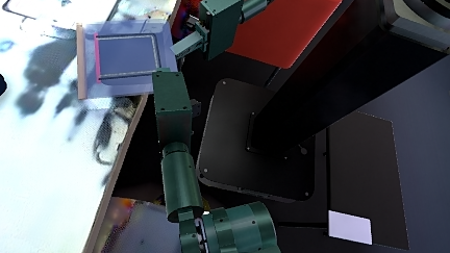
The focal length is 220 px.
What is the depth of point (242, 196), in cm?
120.8
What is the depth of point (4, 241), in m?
0.327
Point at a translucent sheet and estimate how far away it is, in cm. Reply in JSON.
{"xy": [133, 46], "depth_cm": 47.3}
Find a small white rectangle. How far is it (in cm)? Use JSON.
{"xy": [349, 226], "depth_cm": 79.0}
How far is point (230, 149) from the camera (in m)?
0.873
